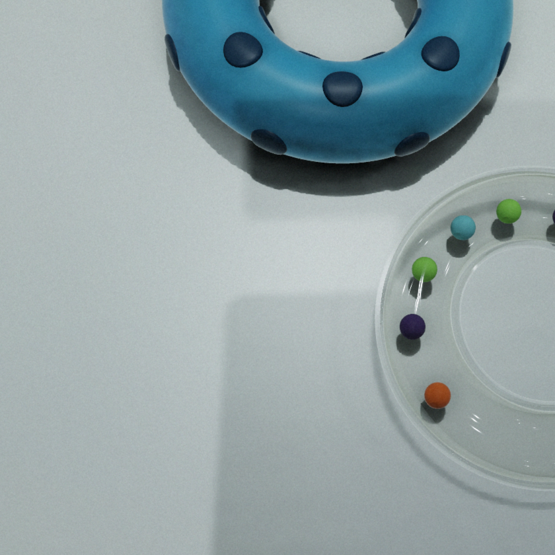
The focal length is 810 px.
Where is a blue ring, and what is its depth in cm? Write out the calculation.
Position in the image: (343, 101)
Endpoints: (181, 72), (502, 72)
Apparent size = 502 - 181 = 321 px
Actual size ≈ 8.5 cm
Depth = focal length × actual size / apparent size = 810 × 8.5 / 321 = 21.4 cm
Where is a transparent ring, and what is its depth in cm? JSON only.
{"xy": [507, 441], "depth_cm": 18.6}
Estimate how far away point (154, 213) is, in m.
0.221
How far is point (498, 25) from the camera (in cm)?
21.6
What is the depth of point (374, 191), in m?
0.226
